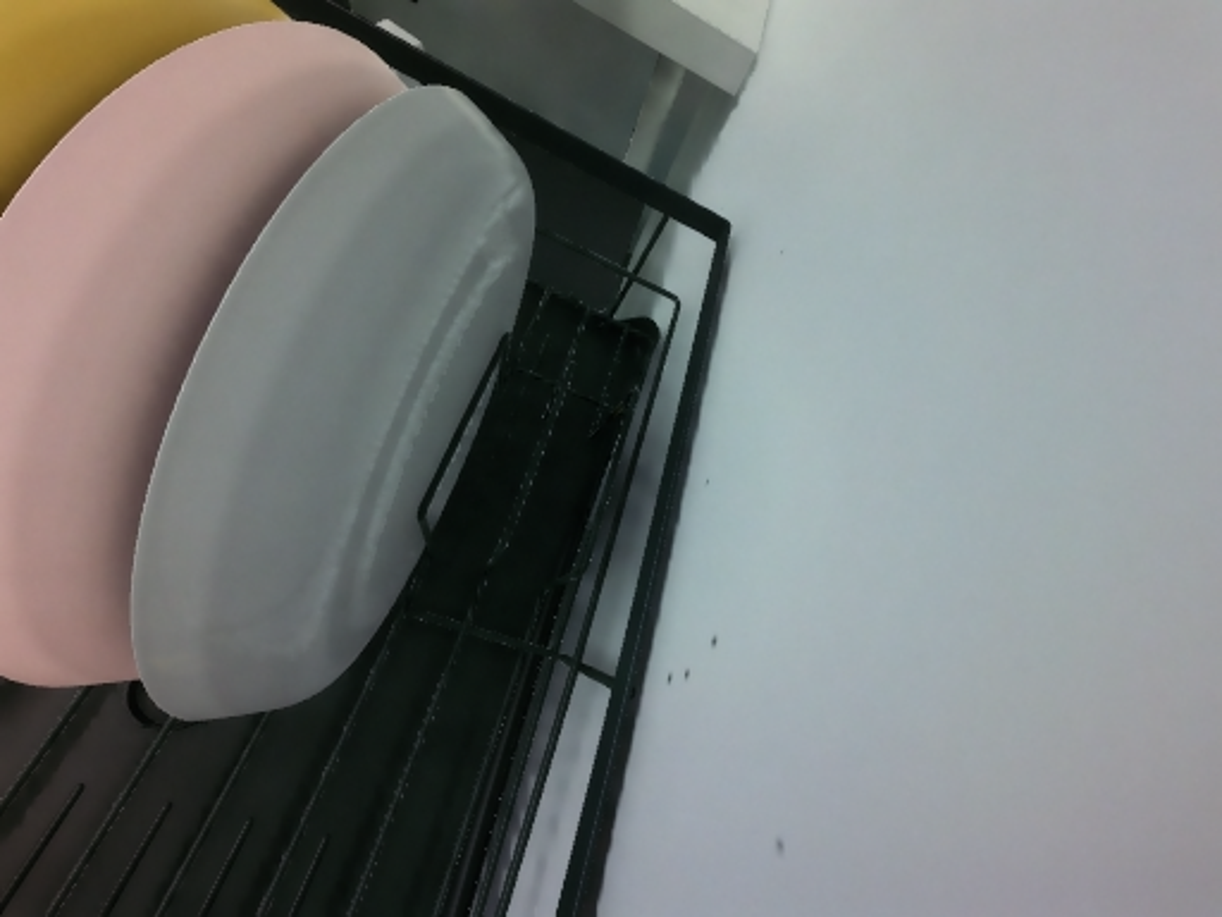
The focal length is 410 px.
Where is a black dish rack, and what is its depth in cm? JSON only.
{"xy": [497, 103], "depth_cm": 18.1}
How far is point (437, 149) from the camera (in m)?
0.075
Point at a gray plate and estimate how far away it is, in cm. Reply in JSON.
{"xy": [299, 431], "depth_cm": 6.0}
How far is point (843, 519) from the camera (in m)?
0.072
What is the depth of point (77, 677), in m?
0.081
